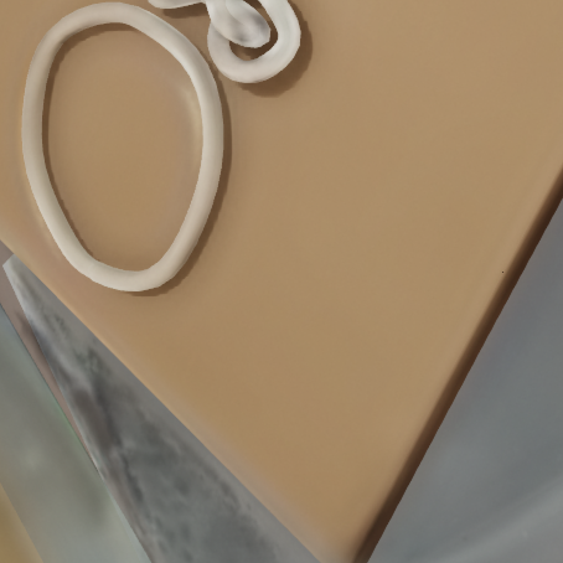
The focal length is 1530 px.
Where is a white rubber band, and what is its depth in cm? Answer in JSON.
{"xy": [32, 133], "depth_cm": 24.8}
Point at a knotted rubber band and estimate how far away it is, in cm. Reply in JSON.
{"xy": [236, 14], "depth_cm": 21.0}
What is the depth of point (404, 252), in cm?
20.0
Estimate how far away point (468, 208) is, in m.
0.192
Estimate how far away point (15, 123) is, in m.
0.256
